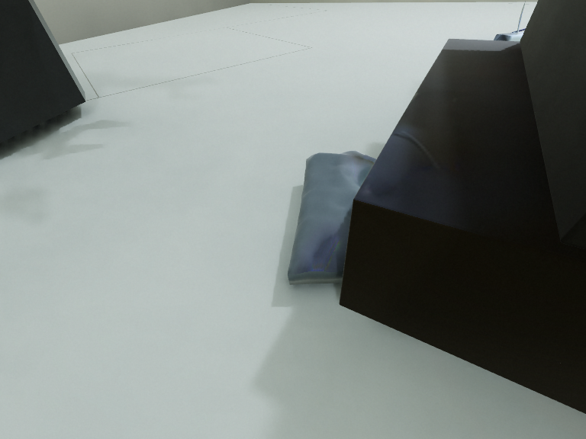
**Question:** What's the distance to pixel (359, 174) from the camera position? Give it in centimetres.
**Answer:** 34.8 cm.

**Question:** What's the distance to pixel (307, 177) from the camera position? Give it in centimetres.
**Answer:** 36.0 cm.

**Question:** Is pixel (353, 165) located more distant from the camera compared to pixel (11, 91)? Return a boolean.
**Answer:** False

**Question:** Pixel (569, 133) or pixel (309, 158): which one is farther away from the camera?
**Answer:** Pixel (309, 158).

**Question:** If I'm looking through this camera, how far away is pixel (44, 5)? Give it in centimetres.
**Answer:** 135.5 cm.

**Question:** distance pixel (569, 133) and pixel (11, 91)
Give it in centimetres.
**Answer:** 83.0 cm.

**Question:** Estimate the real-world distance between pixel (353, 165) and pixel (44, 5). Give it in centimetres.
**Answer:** 194.3 cm.

